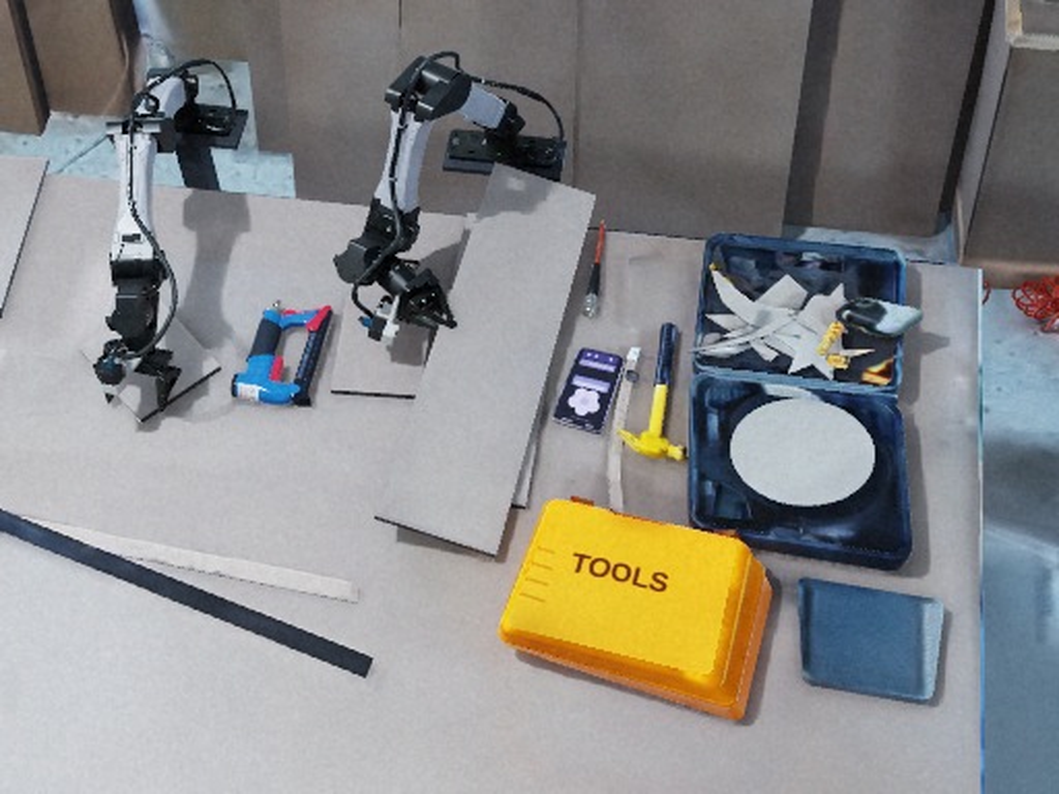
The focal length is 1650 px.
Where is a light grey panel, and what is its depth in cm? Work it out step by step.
Pixel: (468, 437)
Edge pixels: (434, 340), (545, 377)
Span in the image = √((545 - 434)² + (377 - 340)²) = 117 px
Actual span ≈ 19.9 cm
Depth = focal length × actual span / span in the image = 1650 × 19.9 / 117 = 280.6 cm
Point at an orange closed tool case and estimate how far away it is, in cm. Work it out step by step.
Pixel: (584, 575)
Edge pixels: (523, 558), (763, 634)
Span in the image = √((763 - 523)² + (634 - 558)²) = 252 px
Actual span ≈ 38.4 cm
Depth = focal length × actual span / span in the image = 1650 × 38.4 / 252 = 251.4 cm
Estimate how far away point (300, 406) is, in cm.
281.2
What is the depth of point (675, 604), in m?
2.478
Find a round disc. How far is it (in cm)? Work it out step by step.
Pixel: (818, 435)
Edge pixels: (730, 452), (874, 452)
Span in the image = 874 - 730 = 144 px
Actual span ≈ 23.3 cm
Depth = focal length × actual span / span in the image = 1650 × 23.3 / 144 = 267.0 cm
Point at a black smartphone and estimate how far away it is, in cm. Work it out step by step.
Pixel: (600, 383)
Edge pixels: (564, 381), (613, 397)
Span in the image = √((613 - 564)² + (397 - 381)²) = 52 px
Actual span ≈ 8.9 cm
Depth = focal length × actual span / span in the image = 1650 × 8.9 / 52 = 282.4 cm
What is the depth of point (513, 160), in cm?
308.5
